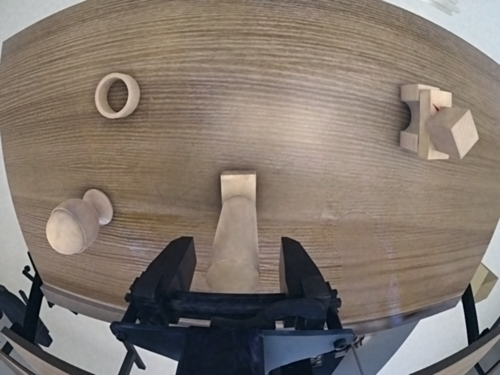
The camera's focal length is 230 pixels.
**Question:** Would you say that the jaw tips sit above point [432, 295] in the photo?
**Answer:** yes

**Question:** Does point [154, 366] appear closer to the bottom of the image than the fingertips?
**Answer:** yes

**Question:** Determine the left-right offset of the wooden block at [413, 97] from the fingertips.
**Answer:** right: 15.5cm

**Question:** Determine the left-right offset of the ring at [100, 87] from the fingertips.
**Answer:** left: 12.6cm

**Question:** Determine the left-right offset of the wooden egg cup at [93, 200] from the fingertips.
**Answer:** left: 15.6cm

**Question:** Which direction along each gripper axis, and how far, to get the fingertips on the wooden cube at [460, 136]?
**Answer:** right: 16.3cm, up: 7.8cm, forward: 0.9cm

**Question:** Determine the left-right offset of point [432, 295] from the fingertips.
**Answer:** right: 31.8cm

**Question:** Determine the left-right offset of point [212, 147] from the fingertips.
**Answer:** left: 2.5cm

